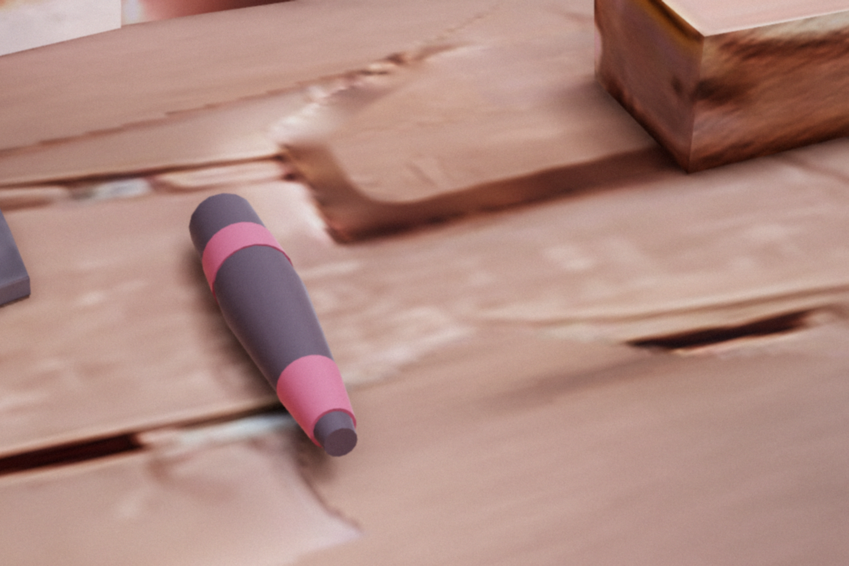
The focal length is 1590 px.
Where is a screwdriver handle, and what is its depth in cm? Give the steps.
Location: (286, 358)
Edge pixels: (243, 345), (312, 305)
Span in pixels = √((312 - 243)² + (345 - 305)²) = 80 px
Real span ≈ 2.5 cm
Depth = focal length × real span / span in pixels = 1590 × 2.5 / 80 = 49.7 cm
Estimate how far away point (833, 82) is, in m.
0.66
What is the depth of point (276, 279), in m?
0.50
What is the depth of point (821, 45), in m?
0.64
